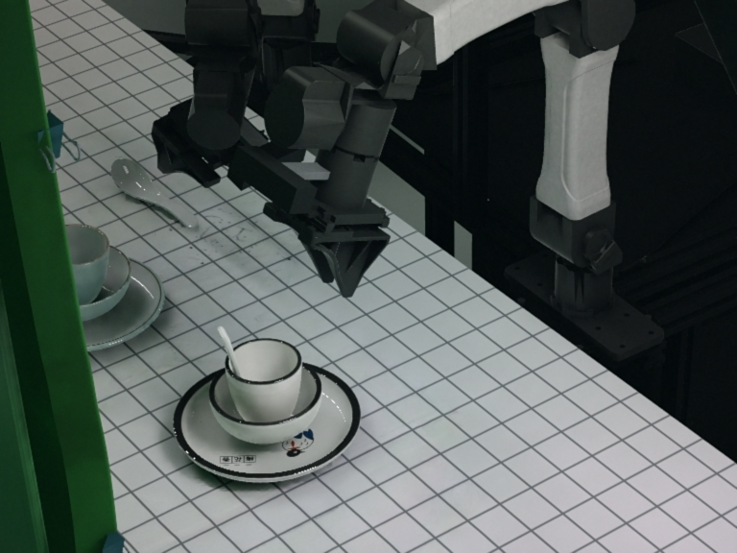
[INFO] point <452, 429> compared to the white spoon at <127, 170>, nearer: point <452, 429>
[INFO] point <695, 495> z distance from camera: 200 cm
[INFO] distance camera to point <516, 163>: 258 cm
